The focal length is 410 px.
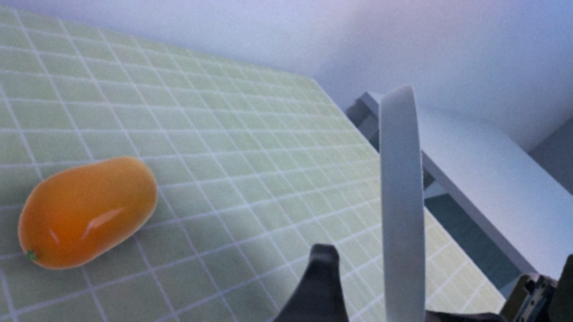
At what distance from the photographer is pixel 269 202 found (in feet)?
1.56

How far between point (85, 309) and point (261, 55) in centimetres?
57.0

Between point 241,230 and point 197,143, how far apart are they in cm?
12.5

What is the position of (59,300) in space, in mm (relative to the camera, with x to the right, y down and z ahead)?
(-148, 91, 264)

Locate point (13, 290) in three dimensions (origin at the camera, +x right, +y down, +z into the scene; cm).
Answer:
(-16.9, 8.0, 25.2)

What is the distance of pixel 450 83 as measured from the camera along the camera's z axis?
4.650 ft

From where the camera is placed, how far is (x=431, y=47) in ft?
3.67

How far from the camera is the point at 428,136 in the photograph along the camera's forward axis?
113.2 cm

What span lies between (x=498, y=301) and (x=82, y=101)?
660mm

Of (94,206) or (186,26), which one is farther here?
(186,26)

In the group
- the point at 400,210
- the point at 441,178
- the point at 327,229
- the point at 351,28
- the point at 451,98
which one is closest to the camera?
the point at 400,210

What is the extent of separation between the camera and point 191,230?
37.2cm

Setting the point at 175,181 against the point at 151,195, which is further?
the point at 175,181

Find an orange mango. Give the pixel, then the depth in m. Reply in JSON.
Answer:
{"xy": [104, 210], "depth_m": 0.268}

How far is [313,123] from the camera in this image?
0.72 metres

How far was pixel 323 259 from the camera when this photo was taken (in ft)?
0.32

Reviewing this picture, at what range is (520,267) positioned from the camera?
88.4 cm

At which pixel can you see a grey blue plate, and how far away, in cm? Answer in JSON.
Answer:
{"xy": [402, 134], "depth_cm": 23.3}
